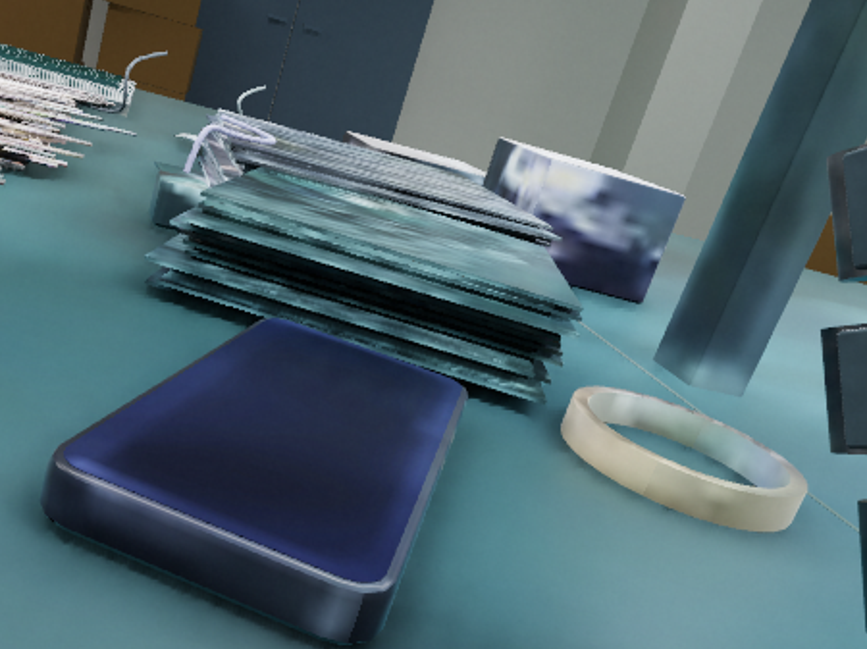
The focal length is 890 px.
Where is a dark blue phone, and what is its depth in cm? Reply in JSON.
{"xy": [180, 478], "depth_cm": 19.8}
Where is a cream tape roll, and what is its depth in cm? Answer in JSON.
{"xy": [686, 430], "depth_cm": 37.5}
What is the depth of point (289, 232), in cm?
36.7
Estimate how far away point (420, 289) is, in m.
0.35
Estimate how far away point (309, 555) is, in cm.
18.3
